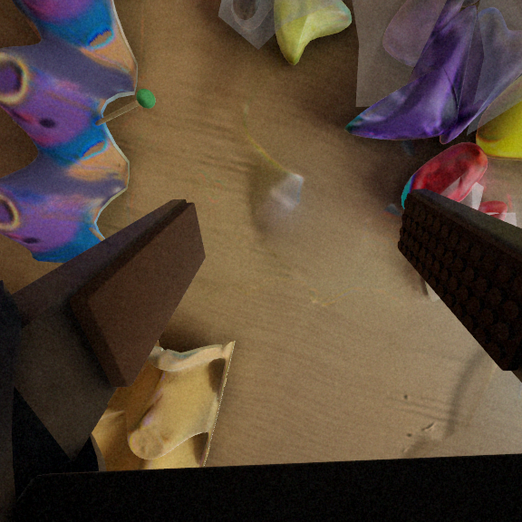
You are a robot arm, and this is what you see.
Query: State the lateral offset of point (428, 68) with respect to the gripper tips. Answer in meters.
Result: 0.059 m right.
